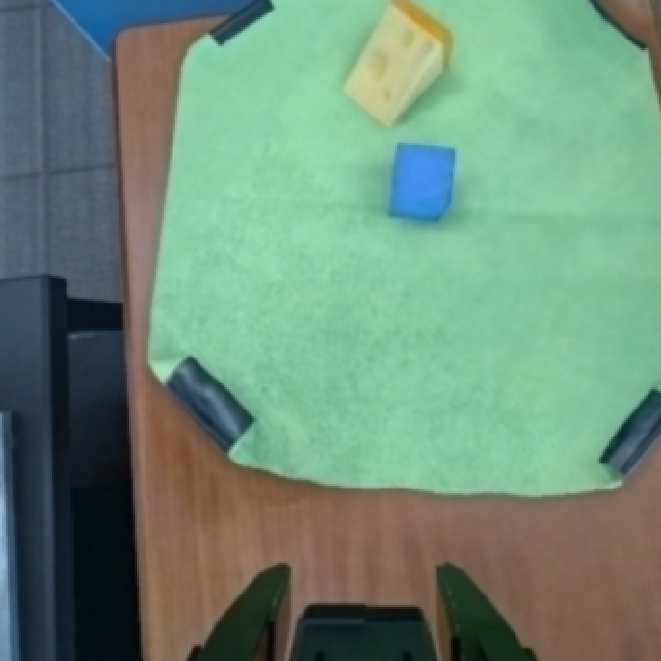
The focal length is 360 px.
Prompt: Determine the distance from the blue cube at column 424, row 195 to the yellow block at column 376, row 79.
a. 15.1cm b. 8.0cm c. 28.8cm d. 4.2cm
Response: b

Prompt: Could you tell me whether the blue cube would fit into a gap 1cm wide?
a. Yes b. No
Response: b

Prompt: Is the blue cube or the yellow block the nearer one?
a. the blue cube b. the yellow block
Response: a

